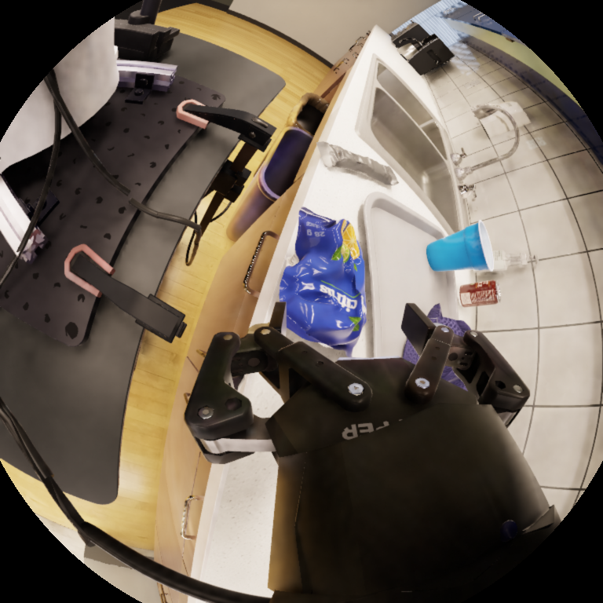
**please estimate depth for the faucet spout at pixel column 506, row 155
I need it in cm. Digits only.**
48.8

**distance camera pixel column 293, row 436
I need it in cm. Digits only.**
6.3

**Let me know the depth of the foil-wrapped bar at pixel column 363, row 166. I need it in cm. Digits only.**
30.1

**Between the blue snack bag at pixel column 326, row 264 and the blue plastic cup at pixel column 458, row 256, which is further from where the shot was taken?**
blue plastic cup

**From this vantage point, how far off is the cabinet door at pixel column 167, row 526 (cm)? Digits only.**
39.2

**Check whether the distance from the camera to pixel column 210, row 323 is below 50 cm.**
No

**Is pixel column 239, row 63 in front of pixel column 435, row 122, as seen from the camera?**
Yes

